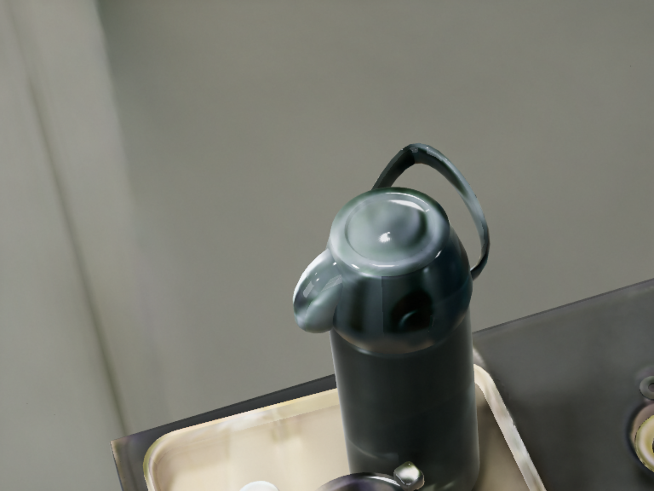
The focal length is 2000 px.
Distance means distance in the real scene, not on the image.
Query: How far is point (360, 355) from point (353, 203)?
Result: roughly 11 cm
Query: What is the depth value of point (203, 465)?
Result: Its depth is about 162 cm.
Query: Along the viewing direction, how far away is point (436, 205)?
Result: Its depth is about 140 cm.
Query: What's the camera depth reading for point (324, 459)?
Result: Estimated at 162 cm.
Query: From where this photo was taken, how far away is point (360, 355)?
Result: Looks like 142 cm.
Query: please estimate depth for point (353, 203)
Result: Somewhere near 141 cm.
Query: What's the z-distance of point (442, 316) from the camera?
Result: It's roughly 139 cm from the lens.
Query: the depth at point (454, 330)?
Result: 142 cm from the camera.
